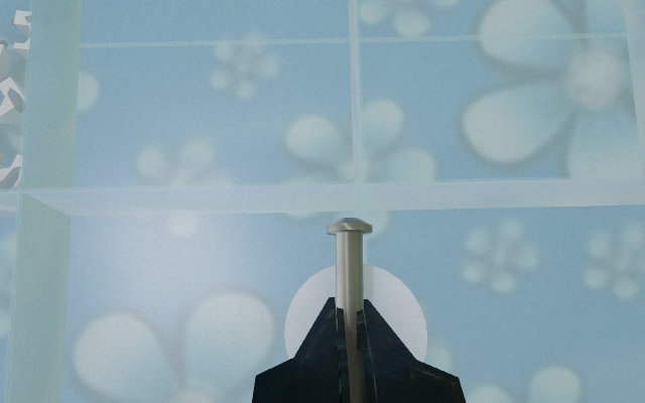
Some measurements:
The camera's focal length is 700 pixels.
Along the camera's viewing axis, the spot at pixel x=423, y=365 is 9.7 centimetres out.
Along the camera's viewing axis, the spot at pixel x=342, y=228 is 11.9 centimetres out.
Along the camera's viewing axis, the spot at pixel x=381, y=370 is 9.5 centimetres out.
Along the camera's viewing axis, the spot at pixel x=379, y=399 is 8.9 centimetres out.
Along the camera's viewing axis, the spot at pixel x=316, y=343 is 10.4 centimetres out.
